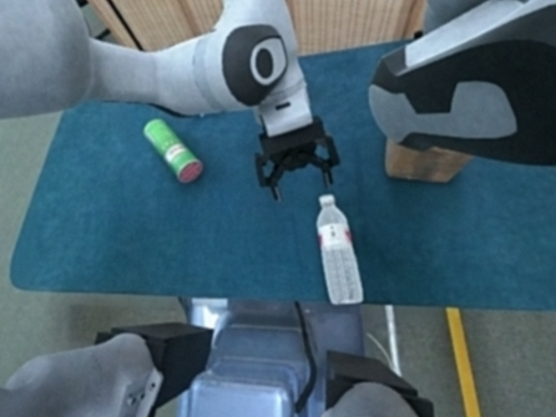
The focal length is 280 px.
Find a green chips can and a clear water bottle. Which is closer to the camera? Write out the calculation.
Green chips can: pixel (166, 145), depth ≈ 73.7 cm
Clear water bottle: pixel (345, 274), depth ≈ 52.9 cm
Compare the depths: 52.9 < 73.7
Closer: clear water bottle
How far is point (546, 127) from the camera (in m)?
0.10
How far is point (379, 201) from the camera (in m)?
0.63
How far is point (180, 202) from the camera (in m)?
0.74
